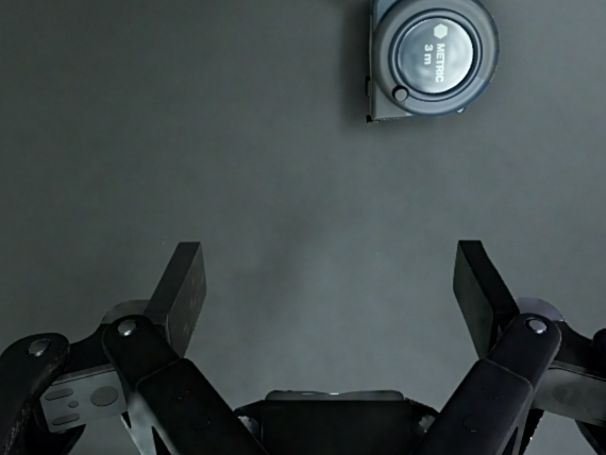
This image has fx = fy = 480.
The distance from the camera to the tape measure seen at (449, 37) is 0.20 m.
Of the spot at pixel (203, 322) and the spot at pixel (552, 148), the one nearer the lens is the spot at pixel (552, 148).
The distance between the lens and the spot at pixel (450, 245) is 0.29 m.
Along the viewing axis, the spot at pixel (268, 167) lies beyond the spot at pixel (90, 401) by 0.15 m.
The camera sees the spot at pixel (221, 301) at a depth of 0.32 m.
